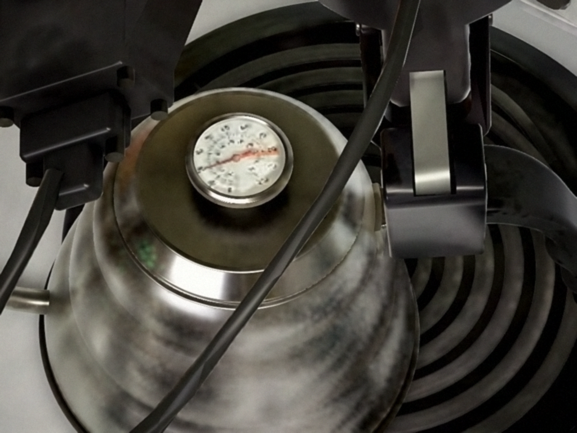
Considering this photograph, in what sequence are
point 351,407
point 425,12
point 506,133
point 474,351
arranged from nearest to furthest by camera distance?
point 425,12 → point 351,407 → point 474,351 → point 506,133

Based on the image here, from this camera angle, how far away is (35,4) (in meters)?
0.438

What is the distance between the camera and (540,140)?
0.788 meters

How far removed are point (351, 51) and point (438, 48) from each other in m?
0.308

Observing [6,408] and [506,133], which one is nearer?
[6,408]

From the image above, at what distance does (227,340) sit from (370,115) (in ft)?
0.200

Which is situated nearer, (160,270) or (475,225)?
(475,225)

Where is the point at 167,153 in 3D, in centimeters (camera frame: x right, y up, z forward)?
(-4.1, 2.1, 64.0)

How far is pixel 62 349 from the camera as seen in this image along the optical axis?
0.691 metres

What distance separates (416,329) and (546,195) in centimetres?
10.5

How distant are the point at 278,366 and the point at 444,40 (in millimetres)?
190

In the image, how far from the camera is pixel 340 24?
0.810 metres

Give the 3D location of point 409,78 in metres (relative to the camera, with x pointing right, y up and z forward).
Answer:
(0.032, 0.036, 0.496)

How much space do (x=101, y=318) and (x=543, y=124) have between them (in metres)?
0.235

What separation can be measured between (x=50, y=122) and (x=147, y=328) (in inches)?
8.78

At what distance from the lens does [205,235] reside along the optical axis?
625 mm

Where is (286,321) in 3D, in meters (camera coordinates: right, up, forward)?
(-0.001, -0.035, 0.629)

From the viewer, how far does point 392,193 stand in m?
0.491

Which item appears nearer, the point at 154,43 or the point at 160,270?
the point at 154,43

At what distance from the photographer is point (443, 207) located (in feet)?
1.621

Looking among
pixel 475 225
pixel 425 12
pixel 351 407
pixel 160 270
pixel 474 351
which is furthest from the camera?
pixel 474 351

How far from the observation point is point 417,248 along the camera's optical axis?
1.745ft

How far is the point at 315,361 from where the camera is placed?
25.60 inches
